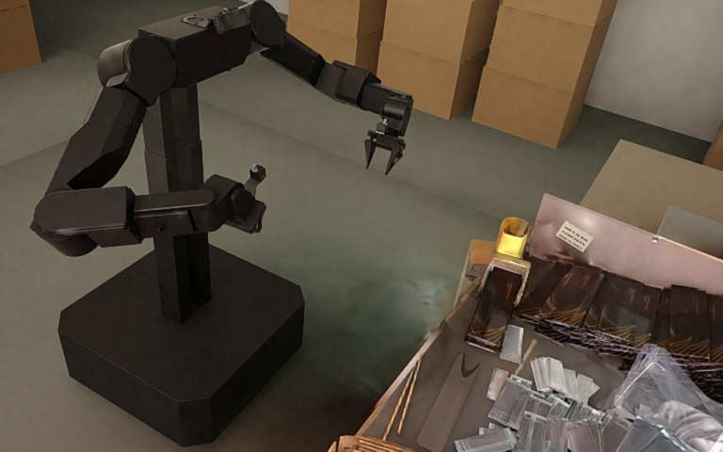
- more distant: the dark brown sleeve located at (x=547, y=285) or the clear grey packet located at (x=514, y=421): dark brown sleeve
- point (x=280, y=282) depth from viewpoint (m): 2.13
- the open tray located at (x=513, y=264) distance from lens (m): 1.60
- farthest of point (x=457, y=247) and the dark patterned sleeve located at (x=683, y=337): point (x=457, y=247)
